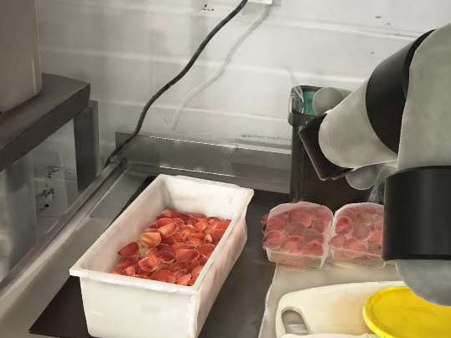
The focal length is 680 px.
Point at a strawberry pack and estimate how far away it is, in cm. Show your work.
Location: (296, 222)
Opposite edges: (262, 231), (331, 236)
Apparent size = √((331 − 262)² + (236 − 231)²) = 69 px
Actual size ≈ 11.4 cm
Distance = focal length × actual size ÷ apparent size = 680 × 11.4 ÷ 69 = 112.3 cm
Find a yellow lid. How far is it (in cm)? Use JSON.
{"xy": [401, 314], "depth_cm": 98.3}
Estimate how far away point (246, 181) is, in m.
1.369
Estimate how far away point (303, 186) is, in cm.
121.5
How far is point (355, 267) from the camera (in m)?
1.121
